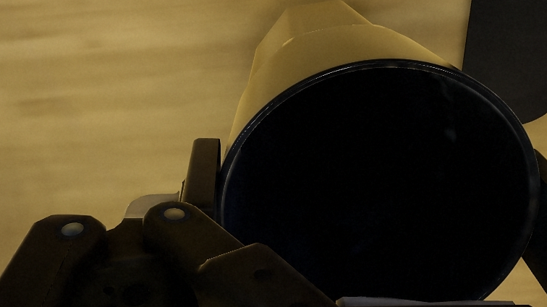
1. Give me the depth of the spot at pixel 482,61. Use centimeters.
about 27.4 centimeters
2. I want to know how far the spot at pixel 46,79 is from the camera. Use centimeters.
about 27.3 centimeters
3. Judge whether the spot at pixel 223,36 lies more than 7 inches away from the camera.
yes
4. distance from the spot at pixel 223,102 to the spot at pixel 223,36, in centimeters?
about 3.1 centimeters
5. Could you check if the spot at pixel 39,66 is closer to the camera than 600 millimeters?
yes
